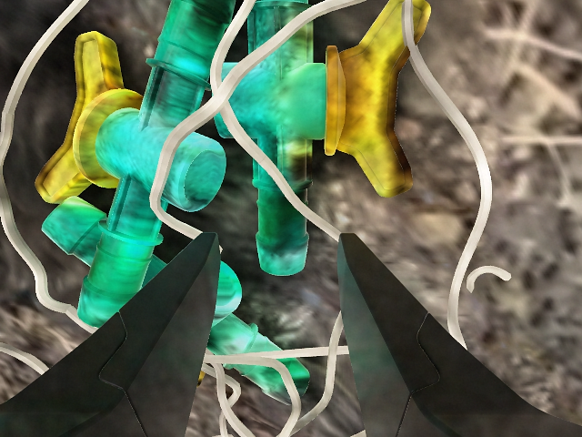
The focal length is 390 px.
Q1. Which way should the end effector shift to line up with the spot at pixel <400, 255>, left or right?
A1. right

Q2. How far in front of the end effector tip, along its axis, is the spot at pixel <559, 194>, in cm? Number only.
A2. 2.0

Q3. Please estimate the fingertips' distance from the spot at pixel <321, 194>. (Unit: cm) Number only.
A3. 2.7

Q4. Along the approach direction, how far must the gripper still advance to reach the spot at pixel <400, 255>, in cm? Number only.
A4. 1.7

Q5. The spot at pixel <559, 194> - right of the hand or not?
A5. yes

